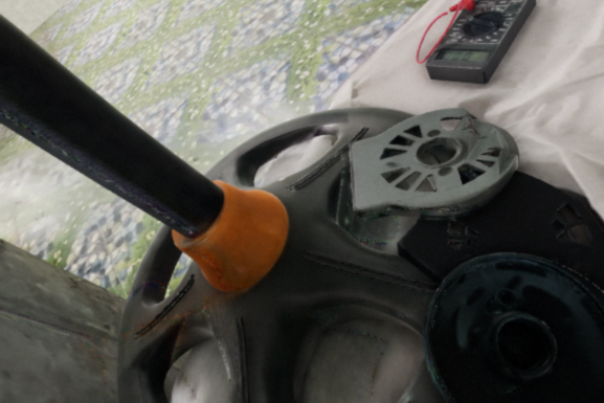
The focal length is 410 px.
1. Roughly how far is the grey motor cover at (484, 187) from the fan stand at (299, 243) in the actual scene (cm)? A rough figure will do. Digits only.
15
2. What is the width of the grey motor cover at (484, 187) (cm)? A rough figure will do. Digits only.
14
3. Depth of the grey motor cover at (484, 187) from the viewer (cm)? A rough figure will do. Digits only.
32
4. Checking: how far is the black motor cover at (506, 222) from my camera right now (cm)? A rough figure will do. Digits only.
31
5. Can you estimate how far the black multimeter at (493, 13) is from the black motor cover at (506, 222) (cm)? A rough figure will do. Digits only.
26
